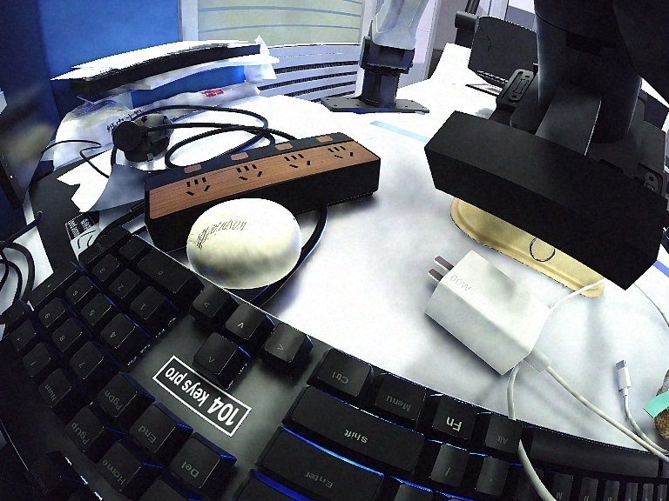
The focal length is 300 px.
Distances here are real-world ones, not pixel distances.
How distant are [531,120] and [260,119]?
1.172ft

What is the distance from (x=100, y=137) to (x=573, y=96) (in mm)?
522

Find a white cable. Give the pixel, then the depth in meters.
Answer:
(621, 384), 0.130 meters

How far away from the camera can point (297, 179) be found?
21.4cm

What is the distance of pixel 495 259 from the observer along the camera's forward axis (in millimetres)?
224

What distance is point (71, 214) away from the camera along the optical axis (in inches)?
8.61

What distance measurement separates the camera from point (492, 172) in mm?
87

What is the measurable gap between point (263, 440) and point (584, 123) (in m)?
0.168

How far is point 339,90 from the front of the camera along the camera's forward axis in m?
1.203

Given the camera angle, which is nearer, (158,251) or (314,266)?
(158,251)

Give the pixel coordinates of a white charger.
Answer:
(483, 314)

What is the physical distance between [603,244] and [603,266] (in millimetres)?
12

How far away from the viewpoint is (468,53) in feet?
2.531

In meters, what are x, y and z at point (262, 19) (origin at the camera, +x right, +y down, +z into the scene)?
(-0.221, -0.713, 0.710)

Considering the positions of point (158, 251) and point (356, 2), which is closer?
point (158, 251)

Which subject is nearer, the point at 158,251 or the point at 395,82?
the point at 158,251

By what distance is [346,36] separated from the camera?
1.060 metres

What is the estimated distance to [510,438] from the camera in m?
0.088

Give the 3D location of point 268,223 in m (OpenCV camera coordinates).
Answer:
(-0.036, -0.015, 0.159)
